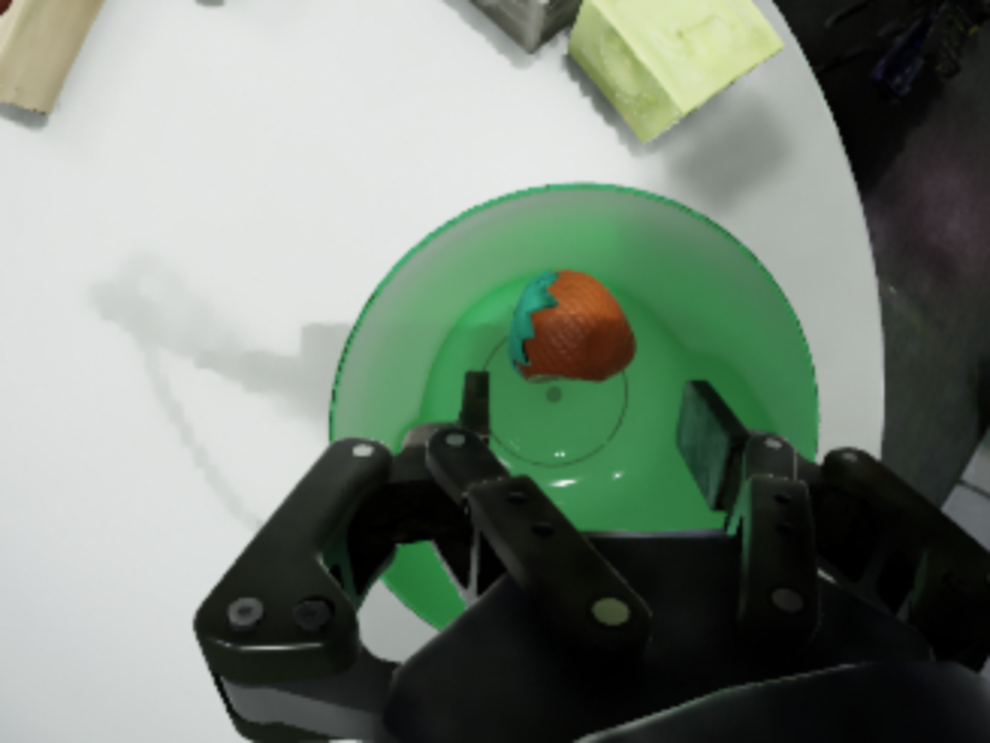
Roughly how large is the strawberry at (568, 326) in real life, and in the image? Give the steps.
Actual size ≈ 4.4 cm
Endpoints: (510, 326), (630, 326)
Size in the image = 630 − 510 = 120 px
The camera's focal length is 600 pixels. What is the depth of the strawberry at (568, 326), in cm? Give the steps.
Depth = focal length × actual size / size in the image = 600 × 4.4 / 120 = 22.0 cm
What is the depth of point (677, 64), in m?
0.177
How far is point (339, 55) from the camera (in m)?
0.222
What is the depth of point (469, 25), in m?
0.221
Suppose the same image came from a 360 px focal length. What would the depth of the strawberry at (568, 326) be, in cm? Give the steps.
Depth = focal length × actual size / size in the image = 360 × 4.4 / 120 = 13.2 cm
